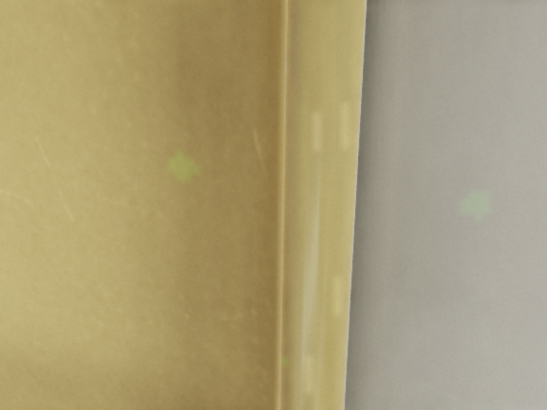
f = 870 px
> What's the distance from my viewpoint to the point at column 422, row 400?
8.7 cm
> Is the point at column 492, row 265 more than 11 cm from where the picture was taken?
no
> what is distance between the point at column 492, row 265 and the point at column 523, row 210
0.6 cm
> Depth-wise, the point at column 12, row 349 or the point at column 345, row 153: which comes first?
the point at column 345, row 153
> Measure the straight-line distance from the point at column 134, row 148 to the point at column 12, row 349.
3.2 cm
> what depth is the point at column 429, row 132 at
7.6 cm
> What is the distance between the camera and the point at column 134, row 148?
8.1 cm
